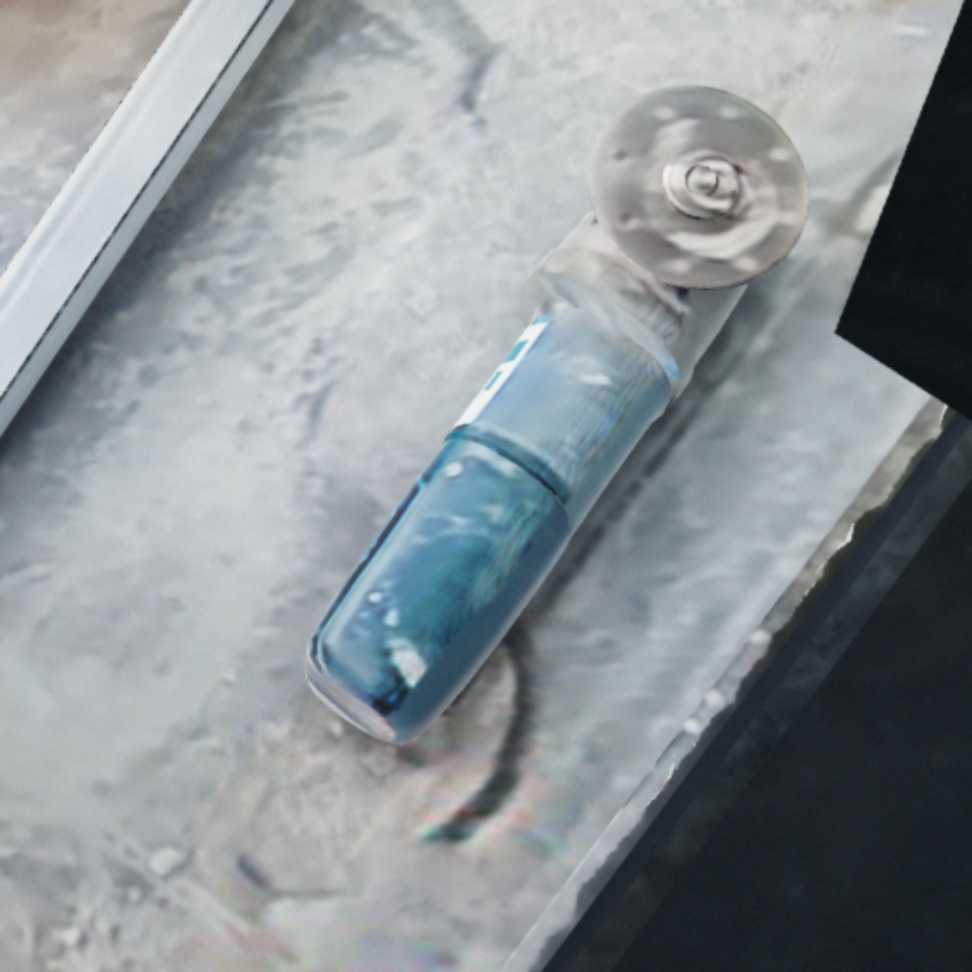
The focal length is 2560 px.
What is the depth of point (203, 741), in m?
1.004
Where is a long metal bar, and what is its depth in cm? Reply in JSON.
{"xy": [28, 321], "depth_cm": 103.7}
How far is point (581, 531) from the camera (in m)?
1.040
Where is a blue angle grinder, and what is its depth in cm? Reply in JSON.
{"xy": [589, 332], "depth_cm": 100.4}
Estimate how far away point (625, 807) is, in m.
0.891
